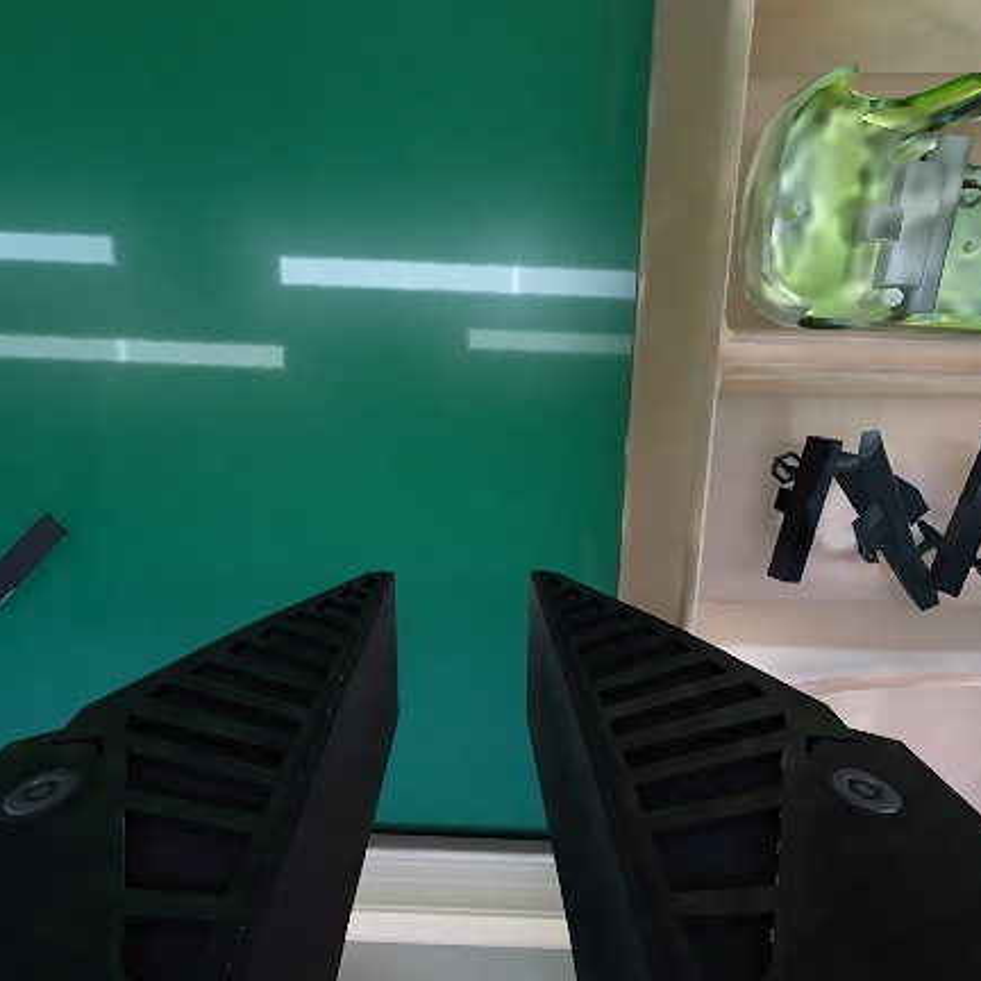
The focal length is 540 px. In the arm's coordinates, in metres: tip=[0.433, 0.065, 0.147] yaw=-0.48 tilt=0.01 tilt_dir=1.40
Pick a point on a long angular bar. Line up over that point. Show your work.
Long angular bar: pixel (952, 571)
Spot straight below the gripper: (466, 523)
Error right in the image ≈ 0.133 m
Error up in the image ≈ -0.008 m
Image right, in the arm's axes = (cos(yaw), sin(yaw)) = (cos(-0.48), sin(-0.48)) = (0.887, -0.462)
Image up, in the arm's axes = (-sin(yaw), cos(yaw)) = (0.462, 0.887)
Move = error right × image right + error up × image up = 0.133 × (0.887, -0.462) + (-0.008) × (0.462, 0.887) = (0.114, -0.069) m
New position = tip + move = (0.433, 0.065) + (0.114, -0.069) = (0.547, -0.004) m
Length of the move = √(0.114² + (-0.069)²) = 0.133 m
Already lined up (within 0.02 m)? 0.133 ≥ 0.02, so no
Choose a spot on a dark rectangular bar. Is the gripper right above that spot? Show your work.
Dark rectangular bar: pixel (46, 537)
Spot straight below the gripper: (466, 523)
Error right in the image ≈ -0.132 m
Error up in the image ≈ -0.004 m
Image right, in the arm's axes = (cos(yaw), sin(yaw)) = (cos(-0.48), sin(-0.48)) = (0.887, -0.462)
Image up, in the arm's axes = (-sin(yaw), cos(yaw)) = (0.462, 0.887)
Move = error right × image right + error up × image up = -0.132 × (0.887, -0.462) + (-0.004) × (0.462, 0.887) = (-0.119, 0.057) m
New position = tip + move = (0.433, 0.065) + (-0.119, 0.057) = (0.314, 0.122) m
Length of the move = √((-0.119)² + 0.057²) = 0.132 m
Lined up (within 0.02 m)? 0.132 ≥ 0.02, so no
